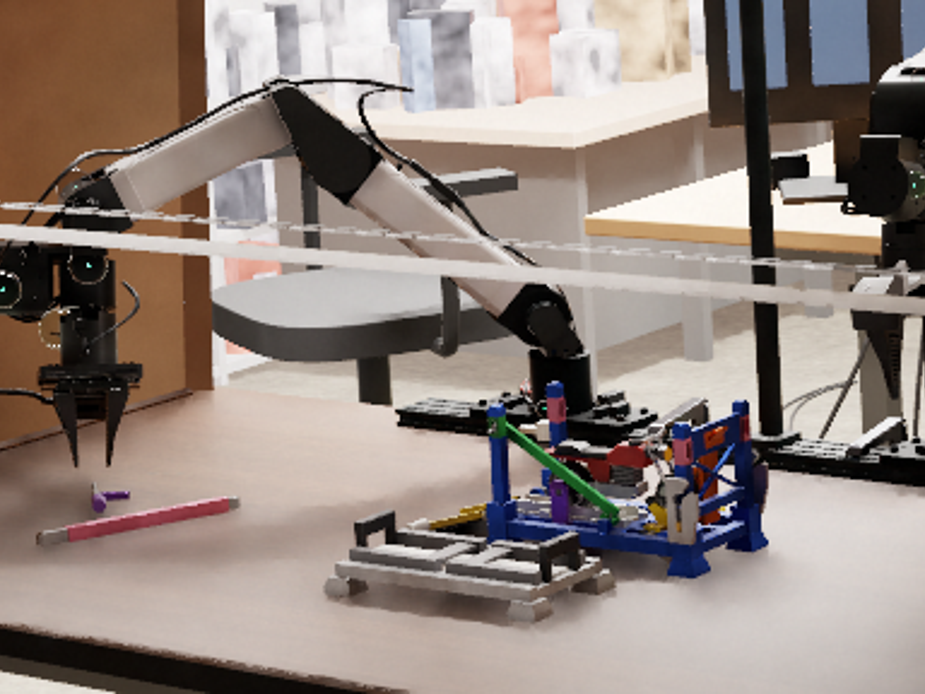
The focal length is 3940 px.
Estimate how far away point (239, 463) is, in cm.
400.8
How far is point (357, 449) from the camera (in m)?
4.035
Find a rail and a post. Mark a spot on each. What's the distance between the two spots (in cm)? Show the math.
Rail: pixel (116, 526), depth ≈ 375.4 cm
Post: pixel (497, 454), depth ≈ 356.9 cm
Difference across the image ≈ 36.2 cm
Depth difference = 375.4 − 356.9 = 18.5 cm
Distance = √(difference across the image² + depth difference²) = √(36.2² + 18.5²) = 40.7 cm
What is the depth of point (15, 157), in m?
4.127
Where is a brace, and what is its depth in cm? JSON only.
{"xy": [545, 461], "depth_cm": 355.2}
